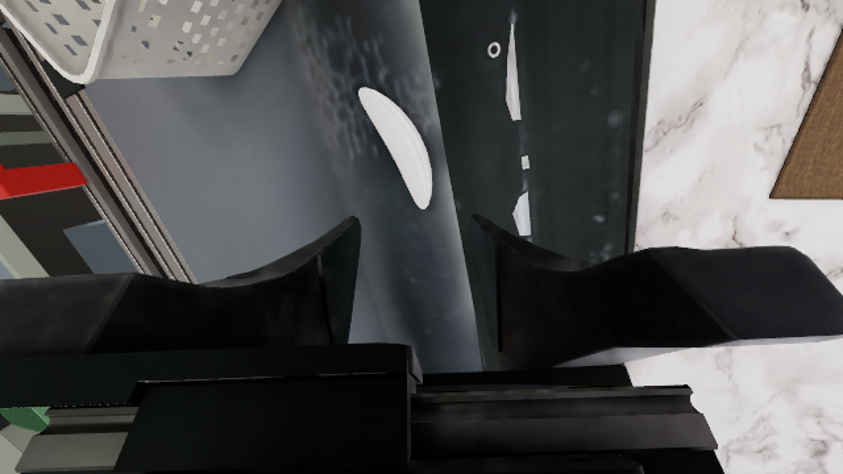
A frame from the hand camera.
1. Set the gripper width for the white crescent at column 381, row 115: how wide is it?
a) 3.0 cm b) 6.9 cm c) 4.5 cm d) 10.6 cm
a
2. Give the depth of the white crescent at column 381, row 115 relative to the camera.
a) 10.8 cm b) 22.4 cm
b
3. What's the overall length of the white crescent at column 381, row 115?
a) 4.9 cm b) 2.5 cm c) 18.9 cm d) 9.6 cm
d
